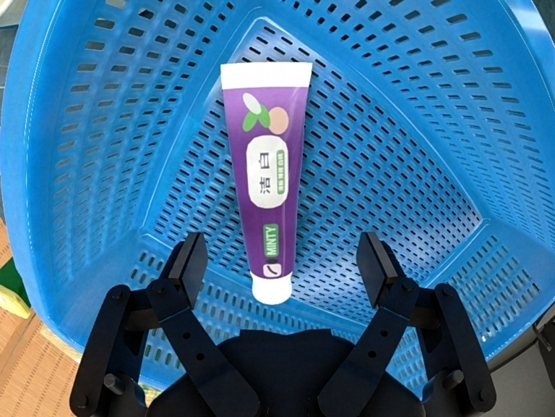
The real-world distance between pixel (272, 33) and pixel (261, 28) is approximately 0.8 centimetres.
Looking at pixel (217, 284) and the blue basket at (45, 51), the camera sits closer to the blue basket at (45, 51).
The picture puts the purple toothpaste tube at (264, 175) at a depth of 13.8 centimetres.
